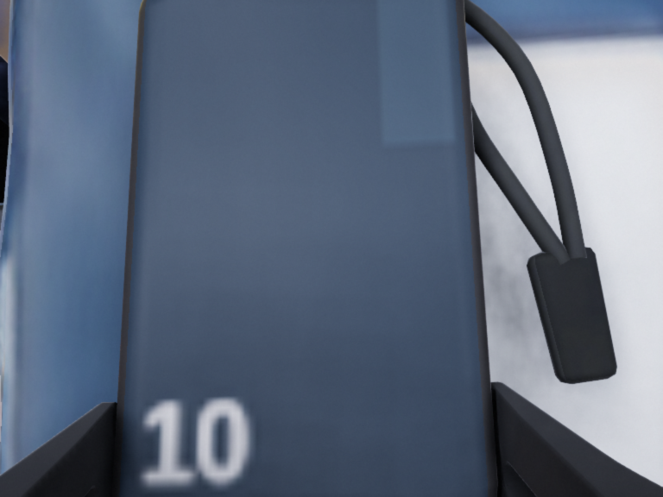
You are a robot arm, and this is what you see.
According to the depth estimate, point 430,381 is 100 mm from the camera.
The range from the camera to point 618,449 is 131 mm.
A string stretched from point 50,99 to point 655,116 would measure 153 mm.
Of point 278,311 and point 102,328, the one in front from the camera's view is point 278,311.
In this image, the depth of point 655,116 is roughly 146 mm.
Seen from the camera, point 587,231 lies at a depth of 139 mm.
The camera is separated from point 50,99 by 149 mm.
